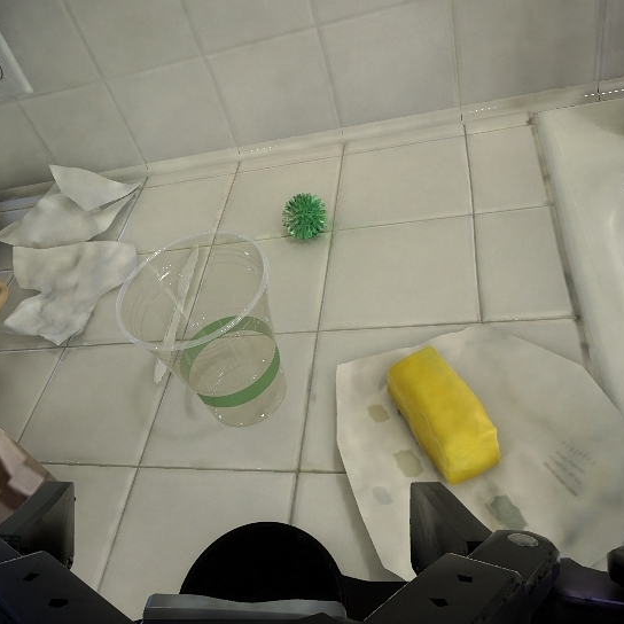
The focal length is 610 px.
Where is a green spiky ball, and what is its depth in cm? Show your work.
Position in the image: (303, 208)
Endpoints: (305, 194), (305, 239)
Size in pixels = 239 - 194 = 45 px
True size ≈ 3.8 cm
Distance = focal length · true size / size in pixels = 610 · 3.8 / 45 = 51.5 cm
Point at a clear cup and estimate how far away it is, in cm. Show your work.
Position in the image: (220, 293)
Endpoints: (151, 253), (285, 375)
Size in pixels = √((285 - 151)² + (375 - 253)²) = 181 px
True size ≈ 11.7 cm
Distance = focal length · true size / size in pixels = 610 · 11.7 / 181 = 39.4 cm
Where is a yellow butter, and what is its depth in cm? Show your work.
Position in the image: (431, 412)
Endpoints: (409, 355), (479, 473)
Size in pixels = √((479 - 409)² + (473 - 355)²) = 137 px
True size ≈ 7.5 cm
Distance = focal length · true size / size in pixels = 610 · 7.5 / 137 = 33.4 cm
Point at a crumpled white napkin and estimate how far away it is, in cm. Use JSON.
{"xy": [69, 310], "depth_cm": 54.7}
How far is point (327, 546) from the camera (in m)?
0.331
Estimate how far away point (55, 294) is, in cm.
57.0
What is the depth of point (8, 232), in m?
0.636
